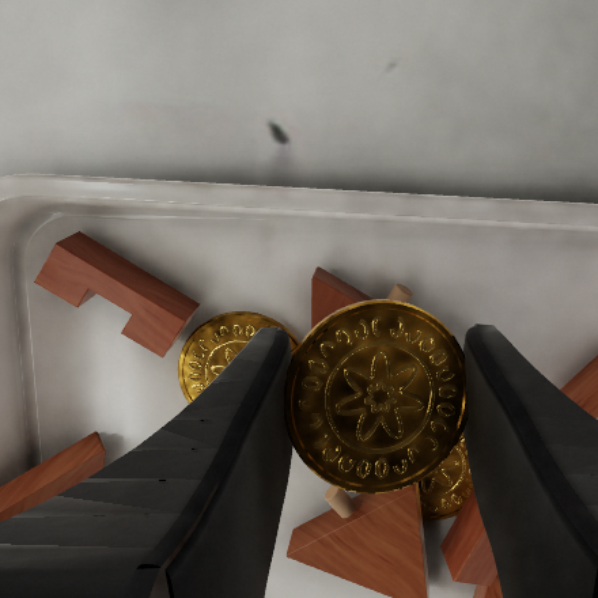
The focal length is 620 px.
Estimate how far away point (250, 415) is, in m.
0.09
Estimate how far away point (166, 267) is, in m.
0.16
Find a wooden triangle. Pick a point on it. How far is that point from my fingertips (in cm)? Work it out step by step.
Where the fingertips would meet: pixel (379, 369), depth ≈ 12.2 cm
Wooden triangle: pixel (377, 529), depth ≈ 16.5 cm
Forward = object depth - fingertip depth = 16.5 - 12.2 = 4.3 cm
Right of the fingertips ≈ -0.1 cm
Down from the fingertips ≈ 5.3 cm
Distance = √(forward² + right² + down²) = √(4.3² + (-0.1)² + 5.3²) = 6.8 cm
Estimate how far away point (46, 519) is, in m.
0.06
